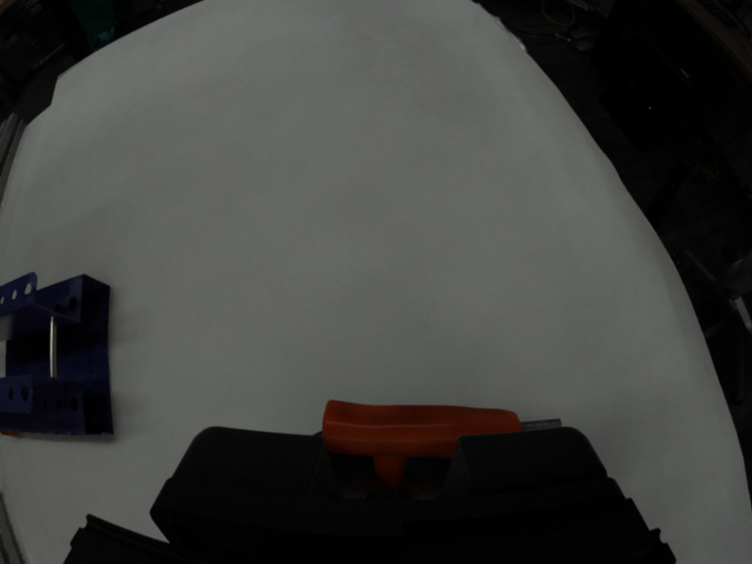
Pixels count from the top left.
- Before grasping the blue holder located at (59, 344), should you move the gripper right? (Y/N)
= N.
- What's the forward offset of the blue holder located at (59, 344) from the fingertips along the tool axis? (in m)
= 0.090
